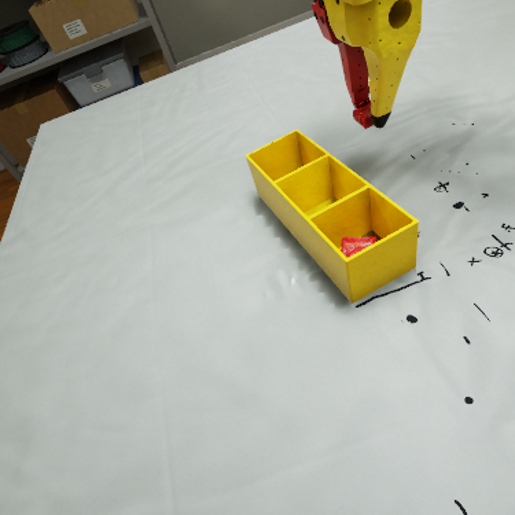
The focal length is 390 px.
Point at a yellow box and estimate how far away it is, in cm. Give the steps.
Position in the image: (316, 221)
Opposite edges: (297, 240), (365, 181)
Apparent size = √((365 - 297)² + (240 - 181)²) = 90 px
Real size ≈ 6.2 cm
Distance = focal length · real size / apparent size = 390 · 6.2 / 90 = 26.9 cm
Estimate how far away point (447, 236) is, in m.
0.255
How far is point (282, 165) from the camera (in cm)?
32.7
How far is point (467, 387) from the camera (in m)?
0.192
